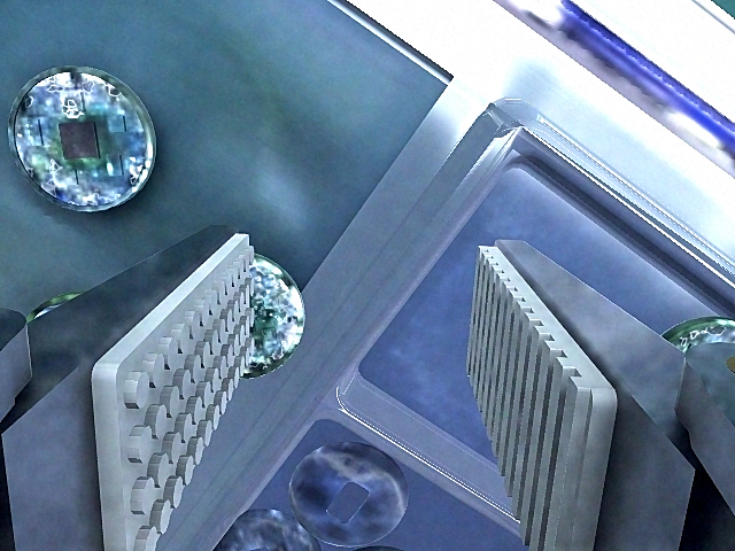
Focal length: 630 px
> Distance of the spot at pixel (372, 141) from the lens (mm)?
~129 mm
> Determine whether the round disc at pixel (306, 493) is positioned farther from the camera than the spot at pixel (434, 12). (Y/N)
Y
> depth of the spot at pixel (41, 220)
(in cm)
~13.4 cm
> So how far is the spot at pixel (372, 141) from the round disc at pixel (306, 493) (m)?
~0.080 m
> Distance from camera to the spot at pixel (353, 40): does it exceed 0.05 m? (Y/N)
Y
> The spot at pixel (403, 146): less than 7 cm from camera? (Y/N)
N
